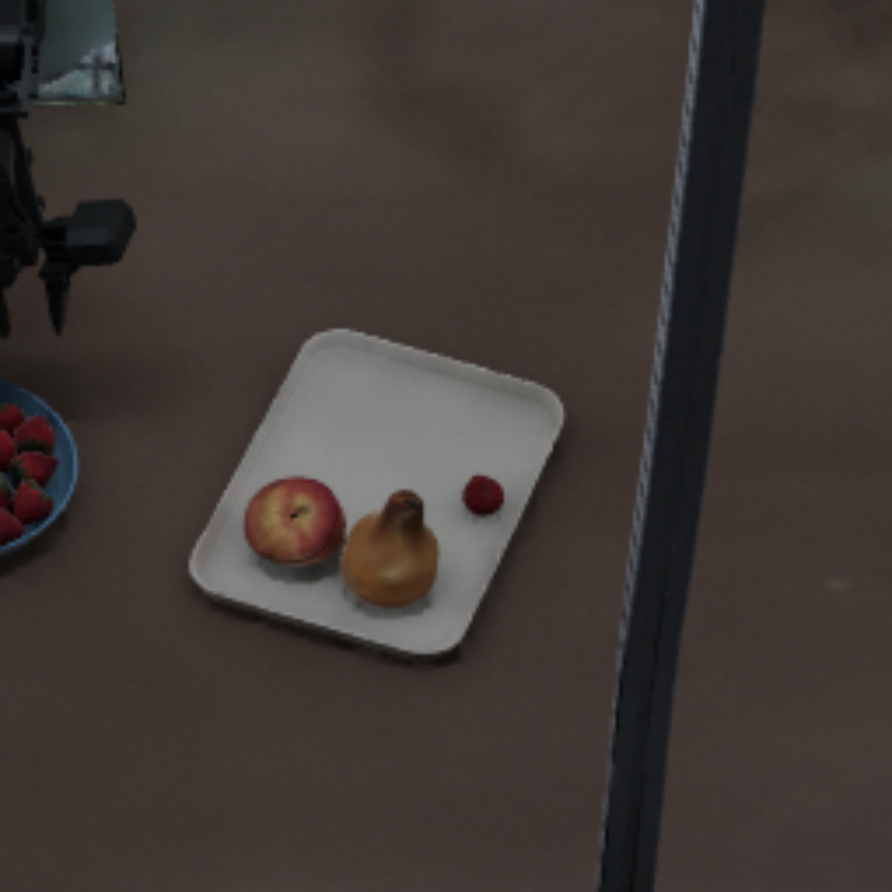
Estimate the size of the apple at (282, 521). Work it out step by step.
Actual size: about 7.7 cm
Endpoints: (245, 521), (345, 521)
Size in the image = 345 - 245 = 100 px
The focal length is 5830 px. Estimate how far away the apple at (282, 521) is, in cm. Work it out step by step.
Depth = focal length * actual size / size in the image = 5830 * 7.7 / 100 = 448.9 cm
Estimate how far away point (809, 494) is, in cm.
457.7
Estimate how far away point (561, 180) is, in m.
4.819
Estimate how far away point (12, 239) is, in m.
4.345
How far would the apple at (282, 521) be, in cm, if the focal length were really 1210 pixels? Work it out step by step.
Depth = focal length * actual size / size in the image = 1210 * 7.7 / 100 = 93.2 cm
